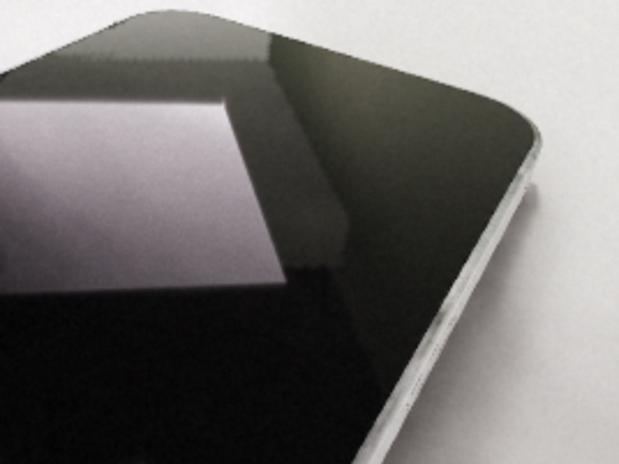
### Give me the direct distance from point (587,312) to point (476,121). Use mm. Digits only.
33

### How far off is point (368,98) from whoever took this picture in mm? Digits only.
114

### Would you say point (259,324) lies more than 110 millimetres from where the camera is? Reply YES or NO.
NO

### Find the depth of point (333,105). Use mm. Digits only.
111

